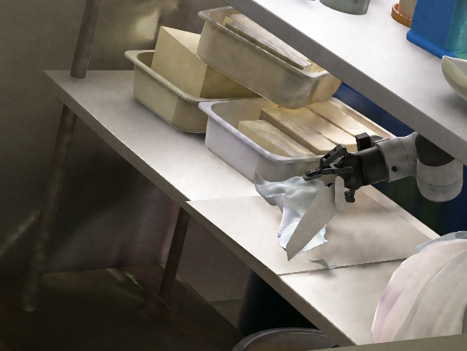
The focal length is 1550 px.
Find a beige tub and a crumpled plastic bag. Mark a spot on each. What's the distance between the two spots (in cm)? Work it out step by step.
Beige tub: at (273, 80), depth ≈ 348.4 cm
Crumpled plastic bag: at (311, 208), depth ≈ 303.3 cm
Difference in the image plane ≈ 28.7 cm
Depth difference = 348.4 - 303.3 = 45.1 cm
Distance = √(difference in the image plane² + depth difference²) = √(28.7² + 45.1²) = 53.5 cm
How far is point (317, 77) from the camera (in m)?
3.468
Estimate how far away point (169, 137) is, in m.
3.555
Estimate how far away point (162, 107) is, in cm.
362.0
